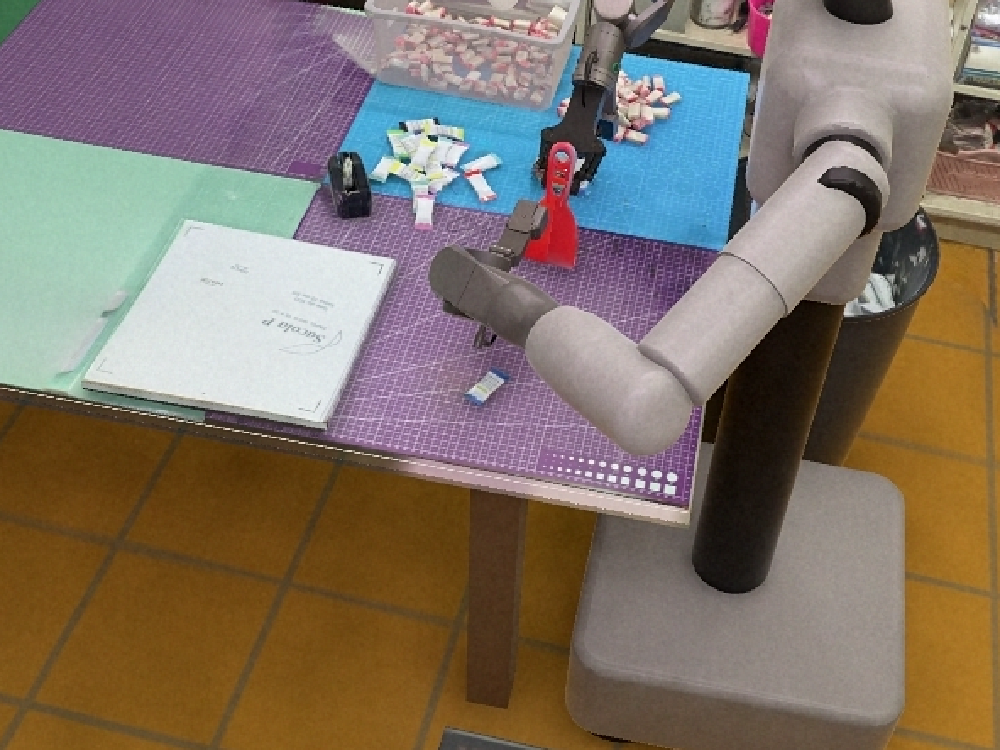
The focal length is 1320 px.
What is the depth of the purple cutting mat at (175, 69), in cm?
215.3
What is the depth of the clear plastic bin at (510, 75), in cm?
207.2
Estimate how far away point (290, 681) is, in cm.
219.8
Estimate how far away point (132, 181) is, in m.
1.897
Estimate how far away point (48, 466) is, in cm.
246.4
